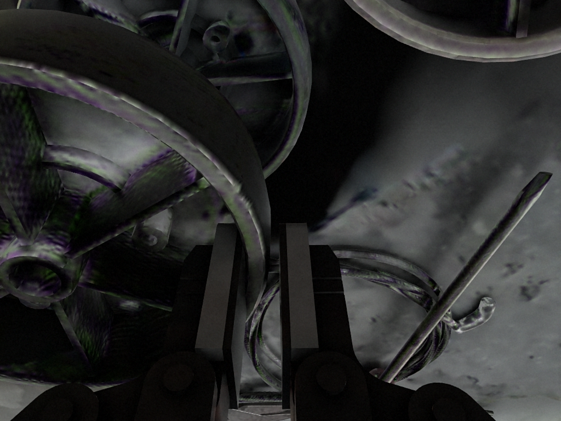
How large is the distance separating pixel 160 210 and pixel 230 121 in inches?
0.96

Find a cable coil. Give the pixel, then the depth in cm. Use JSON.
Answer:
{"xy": [433, 343], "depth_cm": 30.0}

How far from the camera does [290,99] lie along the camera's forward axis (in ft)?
0.646

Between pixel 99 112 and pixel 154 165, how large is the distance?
17mm

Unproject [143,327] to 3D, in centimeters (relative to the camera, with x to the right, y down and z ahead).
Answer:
(-4.5, 3.9, 15.5)

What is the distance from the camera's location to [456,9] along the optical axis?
0.426 feet

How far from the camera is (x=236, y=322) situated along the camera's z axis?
9.4 cm

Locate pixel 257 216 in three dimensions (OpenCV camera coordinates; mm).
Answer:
(-5, 1, 98)

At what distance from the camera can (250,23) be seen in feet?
0.579

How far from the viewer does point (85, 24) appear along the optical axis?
0.092m

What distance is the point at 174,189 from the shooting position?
0.314ft

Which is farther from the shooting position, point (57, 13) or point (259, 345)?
point (259, 345)

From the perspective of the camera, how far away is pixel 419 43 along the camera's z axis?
115 millimetres

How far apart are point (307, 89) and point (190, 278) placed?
3.63 inches

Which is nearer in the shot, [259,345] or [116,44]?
[116,44]

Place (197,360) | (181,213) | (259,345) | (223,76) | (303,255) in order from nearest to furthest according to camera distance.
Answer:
1. (197,360)
2. (303,255)
3. (181,213)
4. (223,76)
5. (259,345)

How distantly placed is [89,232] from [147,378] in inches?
1.63

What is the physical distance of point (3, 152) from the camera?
0.093 meters
